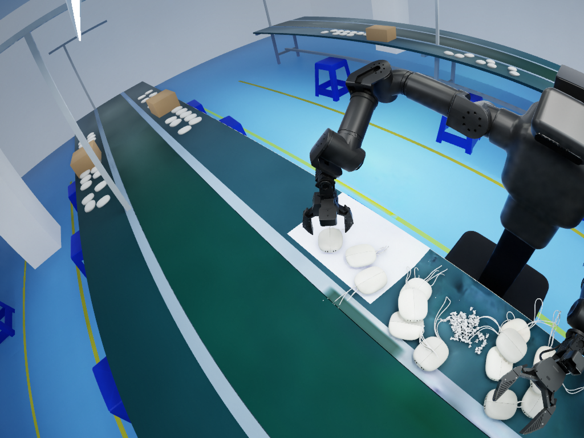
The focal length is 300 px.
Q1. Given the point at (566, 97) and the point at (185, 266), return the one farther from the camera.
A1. point at (185, 266)

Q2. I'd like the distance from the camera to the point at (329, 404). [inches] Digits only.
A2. 26.6

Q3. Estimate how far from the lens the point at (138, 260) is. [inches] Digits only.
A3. 46.2

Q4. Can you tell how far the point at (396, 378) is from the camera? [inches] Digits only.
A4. 27.0

